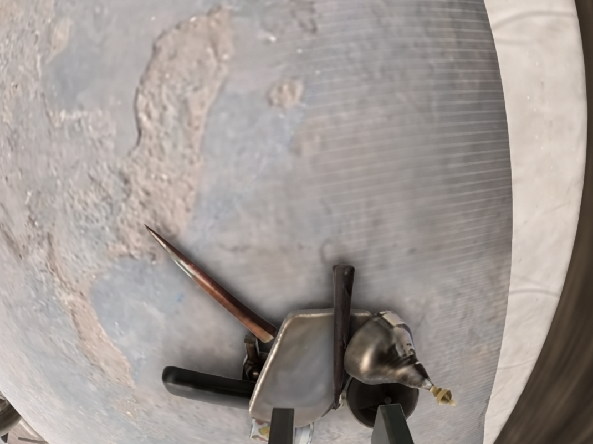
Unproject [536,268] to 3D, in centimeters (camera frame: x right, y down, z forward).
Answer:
(18.2, 3.5, 18.2)

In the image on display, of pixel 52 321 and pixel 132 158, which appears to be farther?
pixel 52 321

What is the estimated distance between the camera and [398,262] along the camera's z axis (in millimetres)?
181

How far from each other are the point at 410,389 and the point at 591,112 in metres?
0.245

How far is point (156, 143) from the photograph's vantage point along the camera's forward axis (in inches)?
6.12

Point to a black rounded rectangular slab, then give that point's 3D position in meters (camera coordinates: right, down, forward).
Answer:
(198, 381), at (-0.067, 0.108, 0.183)

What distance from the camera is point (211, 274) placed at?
7.27 inches

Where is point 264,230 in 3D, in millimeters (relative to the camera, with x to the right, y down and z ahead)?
(-18, 5, 174)

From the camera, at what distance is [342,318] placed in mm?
172

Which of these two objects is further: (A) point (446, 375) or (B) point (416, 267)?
(A) point (446, 375)

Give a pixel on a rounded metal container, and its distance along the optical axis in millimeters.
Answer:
(376, 358), 163 millimeters

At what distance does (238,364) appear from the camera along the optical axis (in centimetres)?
21.4

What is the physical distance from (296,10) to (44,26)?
164 millimetres

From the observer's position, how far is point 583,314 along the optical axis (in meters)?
0.161

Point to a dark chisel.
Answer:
[342, 297]

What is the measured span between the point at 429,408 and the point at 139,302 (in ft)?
0.899

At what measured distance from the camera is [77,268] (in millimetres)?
185

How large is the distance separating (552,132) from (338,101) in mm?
144

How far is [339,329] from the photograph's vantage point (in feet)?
0.569

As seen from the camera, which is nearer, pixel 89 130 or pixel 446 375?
pixel 89 130
